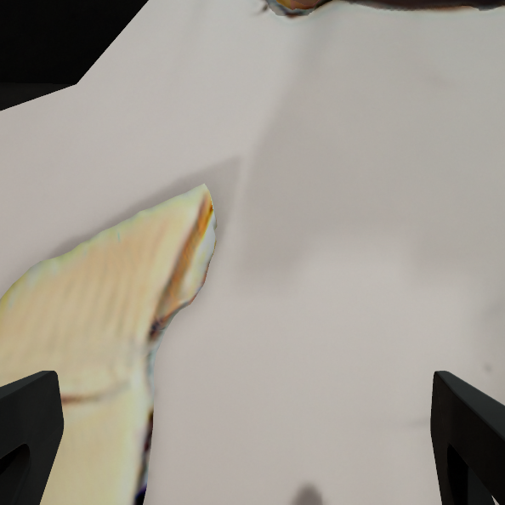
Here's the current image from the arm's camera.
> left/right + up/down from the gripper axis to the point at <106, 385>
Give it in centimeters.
left 4.3 centimetres, down 2.5 centimetres
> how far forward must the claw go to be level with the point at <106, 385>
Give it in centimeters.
4.0 centimetres
